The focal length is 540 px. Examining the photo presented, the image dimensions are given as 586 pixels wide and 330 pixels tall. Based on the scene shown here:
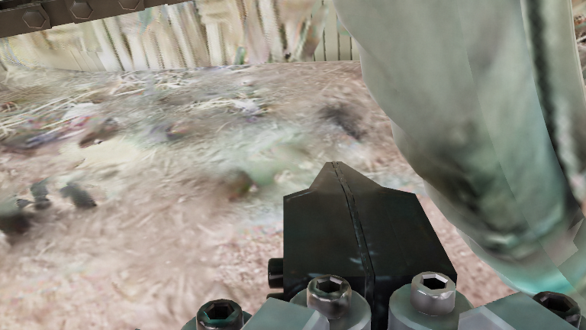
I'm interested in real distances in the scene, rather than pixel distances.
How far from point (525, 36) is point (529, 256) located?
0.065 metres

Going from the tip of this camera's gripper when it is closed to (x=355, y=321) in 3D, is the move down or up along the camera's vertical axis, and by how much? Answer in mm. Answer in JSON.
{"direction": "down", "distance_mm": 17}

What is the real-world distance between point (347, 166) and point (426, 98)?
2.3 centimetres

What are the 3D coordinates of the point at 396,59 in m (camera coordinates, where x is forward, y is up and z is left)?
(0.107, 0.021, -0.020)

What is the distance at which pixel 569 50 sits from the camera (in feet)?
0.376

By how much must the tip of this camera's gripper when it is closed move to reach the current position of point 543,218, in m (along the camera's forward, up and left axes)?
(0.002, -0.013, -0.054)

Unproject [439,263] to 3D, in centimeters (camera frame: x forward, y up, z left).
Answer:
(7.6, -1.4, -2.1)

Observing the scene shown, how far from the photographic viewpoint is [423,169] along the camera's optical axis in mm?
134

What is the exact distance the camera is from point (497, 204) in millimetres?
132

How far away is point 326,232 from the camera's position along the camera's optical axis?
0.085m

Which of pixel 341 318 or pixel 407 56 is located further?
pixel 407 56

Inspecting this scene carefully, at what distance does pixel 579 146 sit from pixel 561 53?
1.16 inches

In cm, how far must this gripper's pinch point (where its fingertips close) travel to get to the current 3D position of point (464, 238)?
5.5

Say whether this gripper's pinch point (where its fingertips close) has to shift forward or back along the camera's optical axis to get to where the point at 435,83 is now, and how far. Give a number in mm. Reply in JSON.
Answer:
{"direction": "back", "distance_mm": 28}

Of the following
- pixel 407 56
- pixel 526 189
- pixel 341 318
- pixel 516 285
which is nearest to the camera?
pixel 341 318

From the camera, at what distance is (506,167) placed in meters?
0.123

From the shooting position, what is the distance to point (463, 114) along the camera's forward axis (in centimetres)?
11.2

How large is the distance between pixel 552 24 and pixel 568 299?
0.068 m

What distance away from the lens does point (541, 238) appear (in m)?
0.141

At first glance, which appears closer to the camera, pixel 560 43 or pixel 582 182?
pixel 560 43

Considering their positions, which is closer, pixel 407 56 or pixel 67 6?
pixel 407 56

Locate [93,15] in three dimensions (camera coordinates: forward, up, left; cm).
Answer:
(14.6, 4.0, 5.4)

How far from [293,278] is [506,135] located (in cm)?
6.7

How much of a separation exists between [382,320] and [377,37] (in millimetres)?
56

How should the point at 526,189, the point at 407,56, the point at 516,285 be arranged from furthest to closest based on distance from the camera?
the point at 516,285, the point at 526,189, the point at 407,56

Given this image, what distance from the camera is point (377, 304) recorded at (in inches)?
2.96

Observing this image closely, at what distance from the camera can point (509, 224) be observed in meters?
0.137
